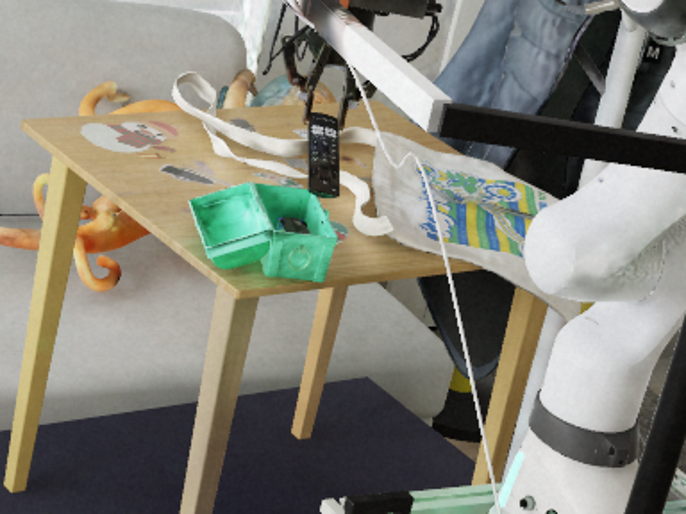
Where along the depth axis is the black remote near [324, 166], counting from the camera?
2.40 m
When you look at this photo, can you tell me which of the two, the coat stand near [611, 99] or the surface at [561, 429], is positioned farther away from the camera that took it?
The coat stand near [611, 99]
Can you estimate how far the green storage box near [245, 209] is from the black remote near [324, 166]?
0.14 m
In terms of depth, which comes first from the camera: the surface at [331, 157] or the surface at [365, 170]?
The surface at [331, 157]
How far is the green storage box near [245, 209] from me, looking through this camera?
2.49 m
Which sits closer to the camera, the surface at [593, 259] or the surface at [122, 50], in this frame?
The surface at [593, 259]
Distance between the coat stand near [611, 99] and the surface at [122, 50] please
1.06 m
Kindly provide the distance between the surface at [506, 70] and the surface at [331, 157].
0.67 m
